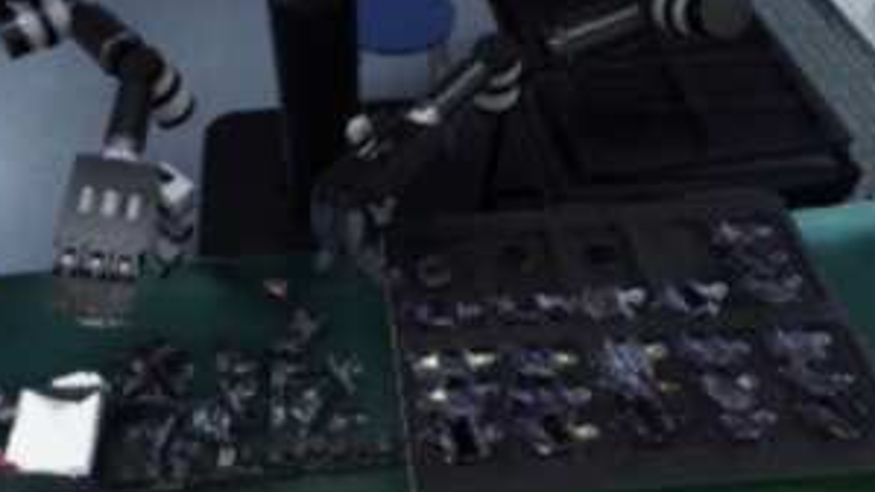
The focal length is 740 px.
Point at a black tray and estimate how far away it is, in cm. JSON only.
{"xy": [662, 232], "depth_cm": 107.6}
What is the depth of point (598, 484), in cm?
83.8
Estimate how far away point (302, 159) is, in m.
1.465
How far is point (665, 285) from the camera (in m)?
0.978
